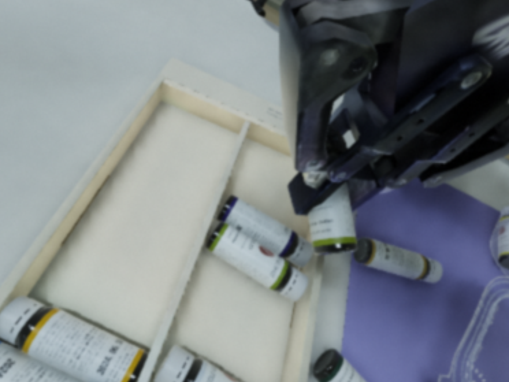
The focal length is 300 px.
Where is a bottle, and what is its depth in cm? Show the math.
Position in the image: (330, 225)
Opposite edges: (327, 198), (336, 253)
Span in pixels = √((336 − 327)² + (253 − 198)²) = 56 px
True span ≈ 2.8 cm
Depth = focal length × true span / span in pixels = 300 × 2.8 / 56 = 15.0 cm
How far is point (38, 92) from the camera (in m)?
0.248
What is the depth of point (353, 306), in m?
0.244
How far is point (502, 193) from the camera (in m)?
0.397
